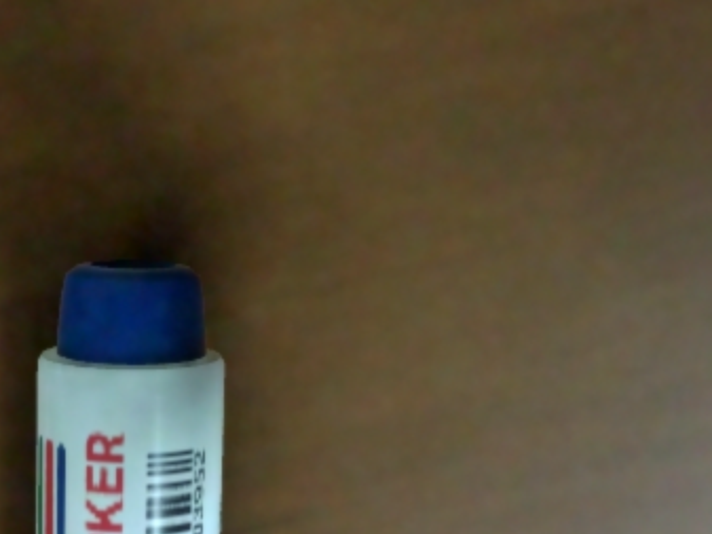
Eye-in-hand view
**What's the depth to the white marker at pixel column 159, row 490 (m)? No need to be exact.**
0.13

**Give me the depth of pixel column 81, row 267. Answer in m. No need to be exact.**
0.13

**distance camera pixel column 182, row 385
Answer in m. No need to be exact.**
0.13

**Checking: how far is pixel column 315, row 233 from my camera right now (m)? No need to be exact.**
0.14

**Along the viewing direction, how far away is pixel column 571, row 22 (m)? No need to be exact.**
0.14

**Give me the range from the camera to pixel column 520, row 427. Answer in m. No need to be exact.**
0.14

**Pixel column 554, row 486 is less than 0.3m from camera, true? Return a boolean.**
True

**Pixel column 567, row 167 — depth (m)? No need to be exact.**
0.14

